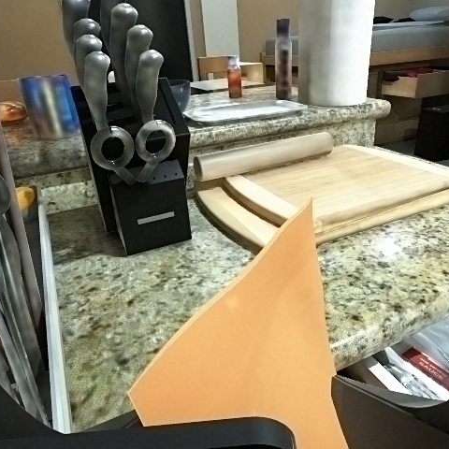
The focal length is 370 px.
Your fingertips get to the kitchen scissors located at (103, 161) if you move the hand one hundred forty-seven millimetres left, ten millimetres up and three hundred three millimetres forward.
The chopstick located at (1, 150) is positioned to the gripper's left.
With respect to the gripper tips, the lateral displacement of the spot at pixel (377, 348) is one hundred thirty-nine millimetres right.
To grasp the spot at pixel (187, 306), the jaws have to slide left.
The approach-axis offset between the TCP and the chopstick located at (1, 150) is one hundred seventy-two millimetres.
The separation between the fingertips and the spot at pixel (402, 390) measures two hundred ninety-seven millimetres.
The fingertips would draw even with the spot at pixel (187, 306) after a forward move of two hundred twenty-two millimetres.
